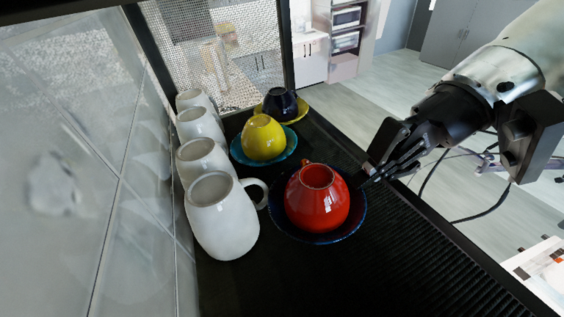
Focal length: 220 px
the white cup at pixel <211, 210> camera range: 0.231 m
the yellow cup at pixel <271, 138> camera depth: 0.398 m
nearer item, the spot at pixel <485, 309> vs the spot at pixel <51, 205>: The spot at pixel <51, 205>
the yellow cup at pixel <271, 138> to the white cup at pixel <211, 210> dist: 0.199 m
